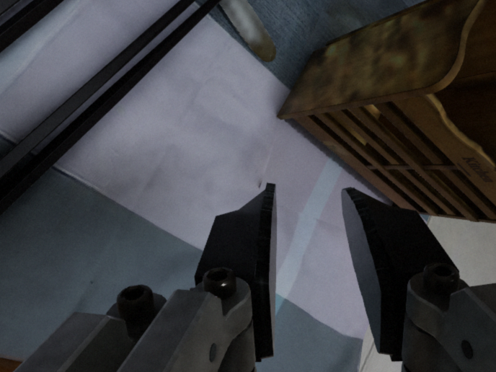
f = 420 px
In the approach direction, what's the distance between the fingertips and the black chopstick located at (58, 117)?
83 mm
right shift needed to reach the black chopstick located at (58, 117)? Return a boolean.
false
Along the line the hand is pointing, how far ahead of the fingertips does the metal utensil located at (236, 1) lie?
173 mm
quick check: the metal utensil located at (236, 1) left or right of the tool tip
left
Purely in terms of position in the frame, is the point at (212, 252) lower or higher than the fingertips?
lower
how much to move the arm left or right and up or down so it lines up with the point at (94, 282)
left: 111 mm; down: 82 mm
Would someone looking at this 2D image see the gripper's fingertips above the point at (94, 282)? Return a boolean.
true
